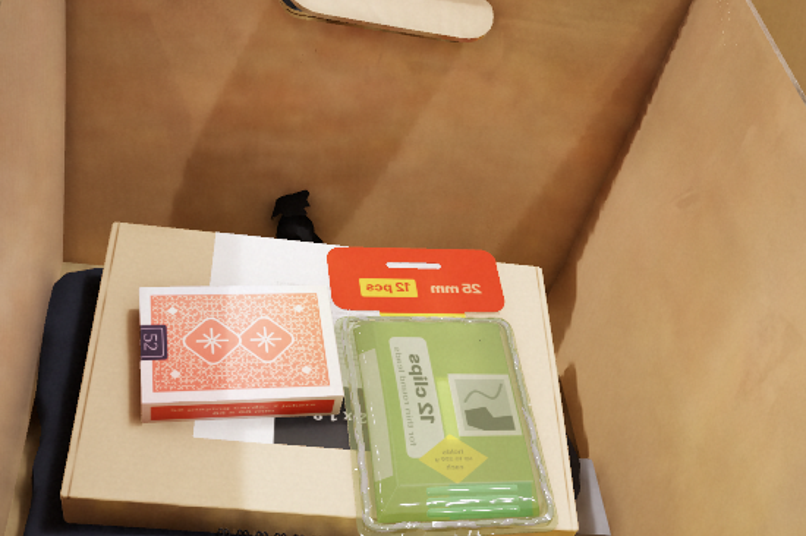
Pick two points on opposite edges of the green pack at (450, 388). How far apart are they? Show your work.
Real size ~ 9.2 cm
Opposite edges: (344, 401), (524, 380)
Size in pixels = sqrt((524 - 344)**2 + (401 - 380)**2) = 181 px
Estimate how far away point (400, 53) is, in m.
0.542
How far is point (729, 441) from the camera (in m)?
0.456
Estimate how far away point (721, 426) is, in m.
0.463
